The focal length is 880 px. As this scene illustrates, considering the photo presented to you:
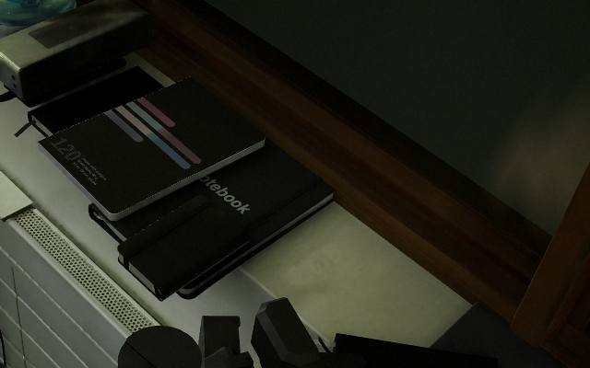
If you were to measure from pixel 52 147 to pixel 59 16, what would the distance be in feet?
0.613

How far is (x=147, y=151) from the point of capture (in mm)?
895

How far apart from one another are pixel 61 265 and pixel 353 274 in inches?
15.17

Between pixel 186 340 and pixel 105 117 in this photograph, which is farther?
pixel 105 117

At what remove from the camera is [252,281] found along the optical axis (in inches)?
32.90

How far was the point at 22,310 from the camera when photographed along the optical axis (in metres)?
1.191

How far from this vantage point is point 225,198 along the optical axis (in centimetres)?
87.9

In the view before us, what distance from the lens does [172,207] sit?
0.860 metres

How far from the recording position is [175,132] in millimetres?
922

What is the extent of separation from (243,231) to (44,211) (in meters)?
0.390

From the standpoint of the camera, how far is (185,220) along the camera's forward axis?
82.5cm

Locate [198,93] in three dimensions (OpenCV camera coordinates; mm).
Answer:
(-106, -100, 974)

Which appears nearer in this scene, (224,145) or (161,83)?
(224,145)

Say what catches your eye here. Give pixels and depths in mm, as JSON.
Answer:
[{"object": "black notebook", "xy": [118, 147], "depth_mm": 895}]

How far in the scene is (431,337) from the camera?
2.655ft

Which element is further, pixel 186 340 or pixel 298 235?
pixel 298 235

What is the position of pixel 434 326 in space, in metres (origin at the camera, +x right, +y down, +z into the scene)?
(0.130, 0.132, 0.819)

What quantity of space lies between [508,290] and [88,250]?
1.656 ft
